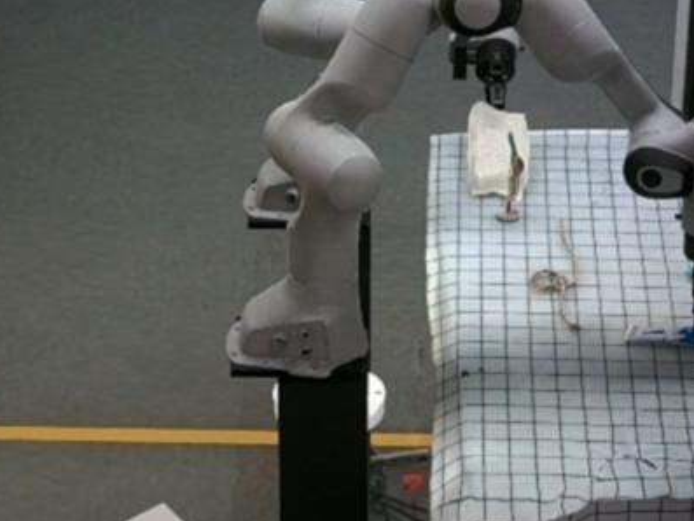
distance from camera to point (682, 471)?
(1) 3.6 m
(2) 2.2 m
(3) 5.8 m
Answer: (1) 3.6 m
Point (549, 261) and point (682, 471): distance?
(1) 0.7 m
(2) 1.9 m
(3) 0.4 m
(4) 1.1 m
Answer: (1) 0.7 m
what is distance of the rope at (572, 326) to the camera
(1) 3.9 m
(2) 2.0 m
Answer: (1) 3.9 m
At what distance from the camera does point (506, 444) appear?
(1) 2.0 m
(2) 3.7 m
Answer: (2) 3.7 m
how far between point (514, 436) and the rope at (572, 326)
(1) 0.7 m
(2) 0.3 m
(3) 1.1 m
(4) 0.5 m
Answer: (2) 0.3 m
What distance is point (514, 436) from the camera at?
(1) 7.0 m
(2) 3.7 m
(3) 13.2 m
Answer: (2) 3.7 m
